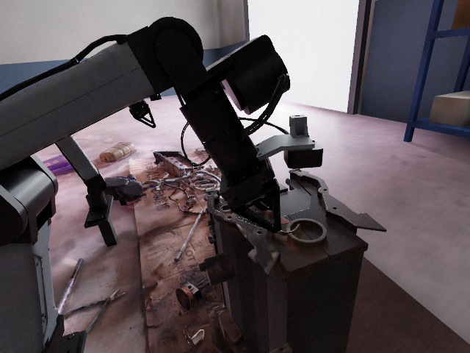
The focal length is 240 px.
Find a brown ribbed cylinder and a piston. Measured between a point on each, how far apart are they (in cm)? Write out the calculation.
Brown ribbed cylinder: at (109, 155), depth ≈ 196.5 cm
Piston: at (190, 296), depth ≈ 70.2 cm
Difference in the image plane ≈ 102.9 cm
Depth difference = 196.5 - 70.2 = 126.3 cm
Straight-line distance = √(difference in the image plane² + depth difference²) = √(102.9² + 126.3²) = 162.9 cm
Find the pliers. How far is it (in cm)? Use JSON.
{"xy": [109, 299], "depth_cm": 78.1}
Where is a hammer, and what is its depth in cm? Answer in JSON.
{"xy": [71, 282], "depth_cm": 84.3}
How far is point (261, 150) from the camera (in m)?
0.31
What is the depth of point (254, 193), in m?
0.28
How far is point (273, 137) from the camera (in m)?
0.32
